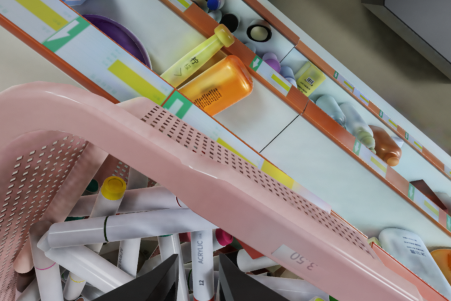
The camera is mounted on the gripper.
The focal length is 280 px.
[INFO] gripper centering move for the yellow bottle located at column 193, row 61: 2cm left and 13cm up.
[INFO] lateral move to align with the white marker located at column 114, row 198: 5cm left.
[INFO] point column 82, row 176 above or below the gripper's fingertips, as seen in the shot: Above.
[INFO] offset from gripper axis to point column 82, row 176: 7cm left and 4cm up.
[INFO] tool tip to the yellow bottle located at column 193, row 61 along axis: 37cm.
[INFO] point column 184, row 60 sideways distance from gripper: 4cm left.
